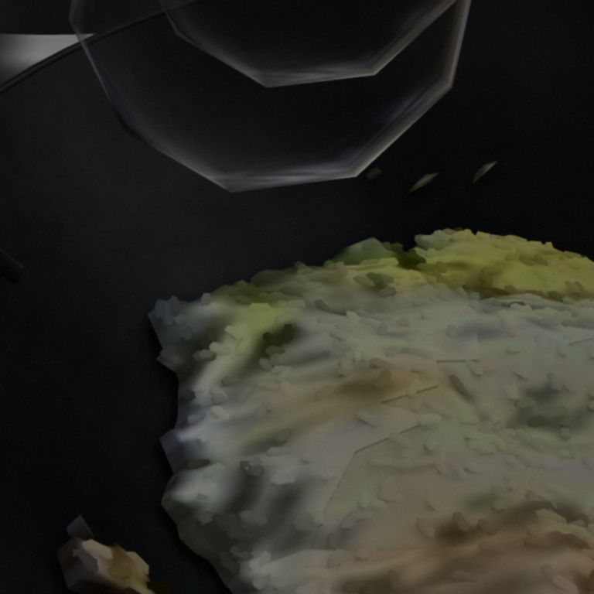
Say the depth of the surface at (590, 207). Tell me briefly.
Roughly 49.7 centimetres from the viewpoint.
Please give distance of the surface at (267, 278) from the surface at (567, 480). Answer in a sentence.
My estimate is 10.5 centimetres.
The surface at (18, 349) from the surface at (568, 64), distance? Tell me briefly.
Looks like 23.4 centimetres.
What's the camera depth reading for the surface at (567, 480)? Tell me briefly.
Depth: 36.5 centimetres.
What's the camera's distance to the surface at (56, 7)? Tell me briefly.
About 68.9 centimetres.
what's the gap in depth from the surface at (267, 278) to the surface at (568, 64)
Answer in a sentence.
The surface at (568, 64) is farther by 8.7 centimetres.
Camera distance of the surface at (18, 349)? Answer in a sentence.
The camera is 35.9 centimetres from the surface at (18, 349).
